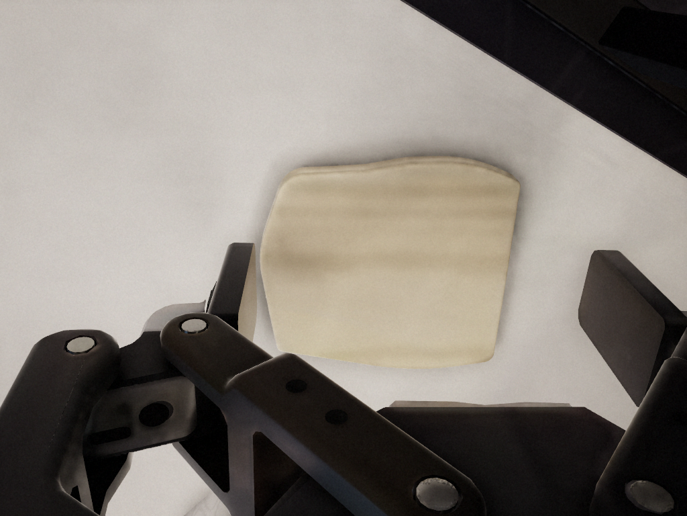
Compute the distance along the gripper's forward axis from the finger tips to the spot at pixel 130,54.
Approximately 8 millimetres.
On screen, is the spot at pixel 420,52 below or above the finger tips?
Above.
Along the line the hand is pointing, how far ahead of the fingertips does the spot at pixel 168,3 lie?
Approximately 8 millimetres.
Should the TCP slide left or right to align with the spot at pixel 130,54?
Left.
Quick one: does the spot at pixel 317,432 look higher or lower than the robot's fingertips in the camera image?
Lower.
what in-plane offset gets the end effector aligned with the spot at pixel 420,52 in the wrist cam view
Right 0 millimetres, up 53 millimetres.
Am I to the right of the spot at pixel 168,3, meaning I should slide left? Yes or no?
Yes.
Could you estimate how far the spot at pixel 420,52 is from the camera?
Approximately 157 millimetres.
